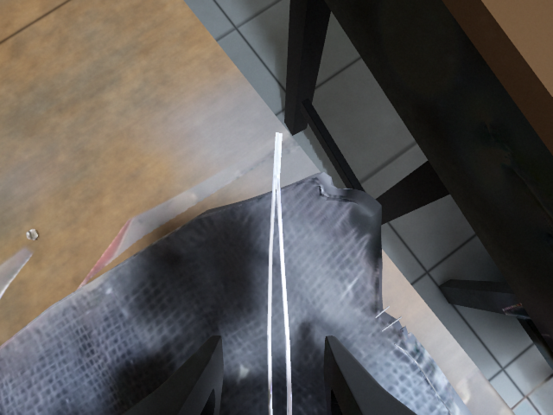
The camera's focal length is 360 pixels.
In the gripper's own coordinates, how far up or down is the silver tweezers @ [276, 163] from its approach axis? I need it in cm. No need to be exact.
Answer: Up by 5 centimeters.
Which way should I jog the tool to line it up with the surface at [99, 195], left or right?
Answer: Left.
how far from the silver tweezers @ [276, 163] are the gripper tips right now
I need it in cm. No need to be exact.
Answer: 7 centimeters.
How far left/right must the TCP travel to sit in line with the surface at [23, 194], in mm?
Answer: Left by 136 millimeters.
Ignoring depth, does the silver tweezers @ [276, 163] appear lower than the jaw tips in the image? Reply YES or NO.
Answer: NO.
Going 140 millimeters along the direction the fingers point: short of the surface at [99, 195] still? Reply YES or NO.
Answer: NO.
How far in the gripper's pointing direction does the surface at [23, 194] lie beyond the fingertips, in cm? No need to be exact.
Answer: 10 centimeters.
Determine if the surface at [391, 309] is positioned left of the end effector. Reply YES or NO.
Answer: NO.
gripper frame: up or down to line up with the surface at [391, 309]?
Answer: Down.
